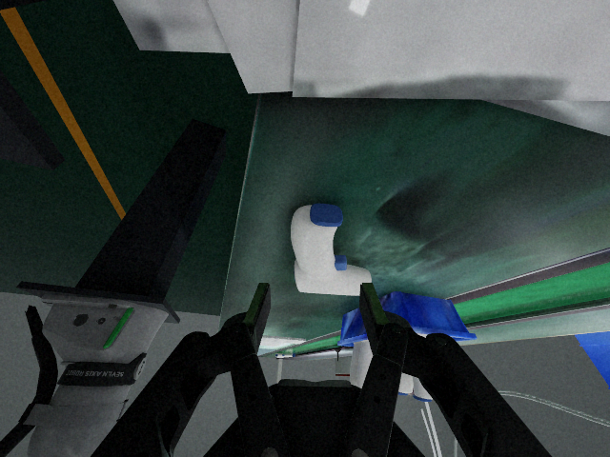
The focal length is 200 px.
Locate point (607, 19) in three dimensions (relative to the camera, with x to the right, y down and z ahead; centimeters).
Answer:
(9.8, -6.8, 6.6)

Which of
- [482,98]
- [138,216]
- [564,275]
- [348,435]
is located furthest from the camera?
[138,216]

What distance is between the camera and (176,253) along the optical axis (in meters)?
0.608

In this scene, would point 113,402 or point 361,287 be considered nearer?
point 361,287

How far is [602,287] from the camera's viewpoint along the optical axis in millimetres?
364

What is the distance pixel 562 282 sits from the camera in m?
0.353

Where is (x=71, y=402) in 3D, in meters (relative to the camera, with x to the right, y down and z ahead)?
(-0.399, 0.297, 0.348)

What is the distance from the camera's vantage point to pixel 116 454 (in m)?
0.064

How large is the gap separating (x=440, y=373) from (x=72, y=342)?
0.594 metres

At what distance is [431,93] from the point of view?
85 millimetres

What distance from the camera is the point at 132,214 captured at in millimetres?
557

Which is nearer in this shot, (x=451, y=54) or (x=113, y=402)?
(x=451, y=54)

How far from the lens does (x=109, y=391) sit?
0.378 meters

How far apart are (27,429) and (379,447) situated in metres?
0.617

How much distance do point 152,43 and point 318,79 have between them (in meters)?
0.066

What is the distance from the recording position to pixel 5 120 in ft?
0.373

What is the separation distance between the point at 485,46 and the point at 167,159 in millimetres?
835
